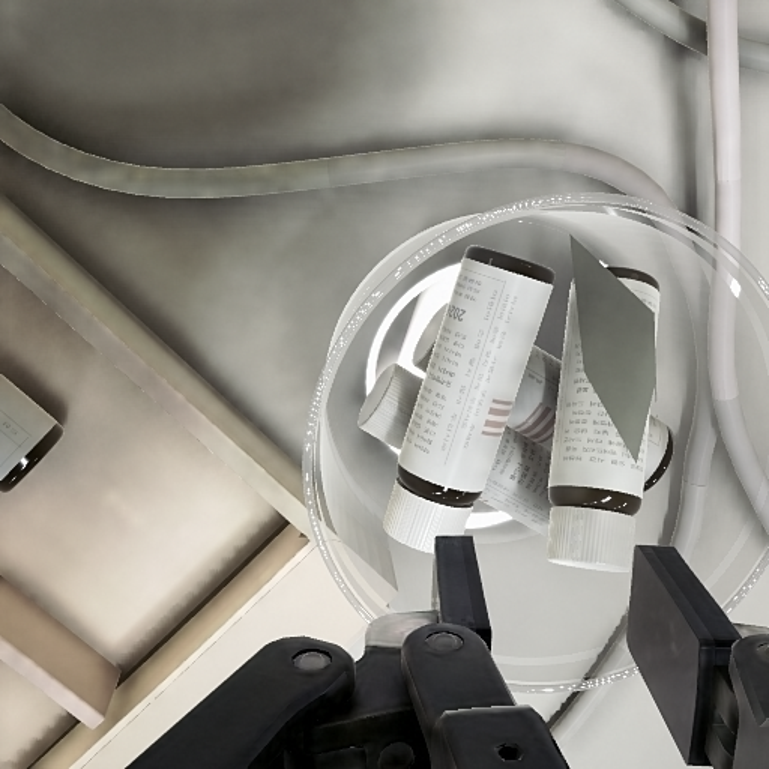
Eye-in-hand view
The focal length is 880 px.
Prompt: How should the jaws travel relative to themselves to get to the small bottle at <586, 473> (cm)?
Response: right 1.8 cm, up 0.4 cm and forward 5.2 cm

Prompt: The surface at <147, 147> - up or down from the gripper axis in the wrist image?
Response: up

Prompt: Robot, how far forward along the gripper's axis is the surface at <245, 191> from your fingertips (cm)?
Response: 7.4 cm

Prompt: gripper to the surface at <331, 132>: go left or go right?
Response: left

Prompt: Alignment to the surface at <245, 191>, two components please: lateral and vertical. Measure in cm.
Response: left 6.8 cm and up 7.2 cm

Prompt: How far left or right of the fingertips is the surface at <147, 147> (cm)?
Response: left 9.7 cm

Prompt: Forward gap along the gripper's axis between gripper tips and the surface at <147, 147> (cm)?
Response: 9.2 cm

